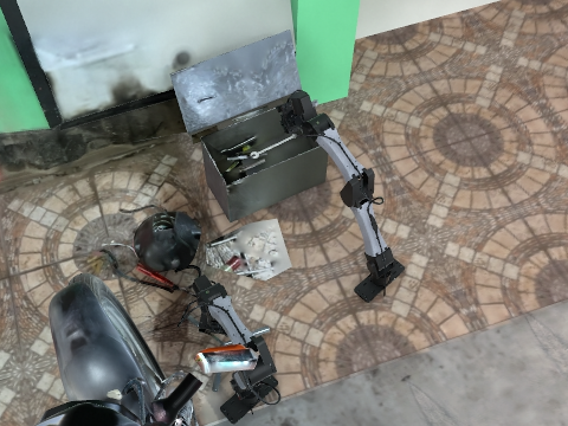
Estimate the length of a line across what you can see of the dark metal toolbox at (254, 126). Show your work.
True size ≈ 59.6 cm
Endpoints: (227, 52), (282, 199)
Size in pixels = √((282 − 227)² + (199 − 52)²) = 157 px
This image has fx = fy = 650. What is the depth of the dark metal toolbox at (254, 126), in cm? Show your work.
Distance = focal length × true size / size in pixels = 650 × 59.6 / 157 = 246.8 cm
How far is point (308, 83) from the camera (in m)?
2.684
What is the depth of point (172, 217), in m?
2.396
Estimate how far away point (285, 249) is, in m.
2.401
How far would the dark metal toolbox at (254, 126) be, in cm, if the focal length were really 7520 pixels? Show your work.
Distance = focal length × true size / size in pixels = 7520 × 59.6 / 157 = 2854.7 cm
